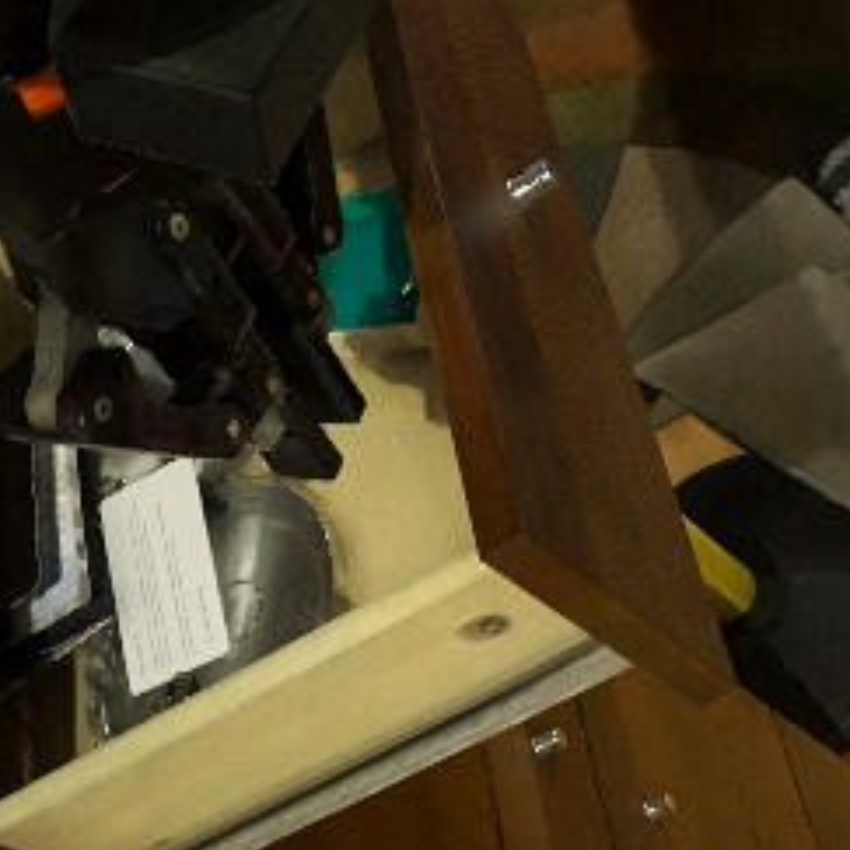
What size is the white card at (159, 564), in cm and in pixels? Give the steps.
Physical size ≈ 8.3 cm
Opposite edges: (143, 479), (181, 671)
Size in the image = √((181 − 143)² + (671 − 479)²) = 196 px
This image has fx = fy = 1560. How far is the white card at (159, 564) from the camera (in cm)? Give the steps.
Depth = focal length × physical size / size in the image = 1560 × 8.3 / 196 = 66.1 cm
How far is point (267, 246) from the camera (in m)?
0.387
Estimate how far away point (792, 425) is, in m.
1.504
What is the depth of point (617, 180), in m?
2.002
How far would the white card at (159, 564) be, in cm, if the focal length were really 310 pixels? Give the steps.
Depth = focal length × physical size / size in the image = 310 × 8.3 / 196 = 13.1 cm
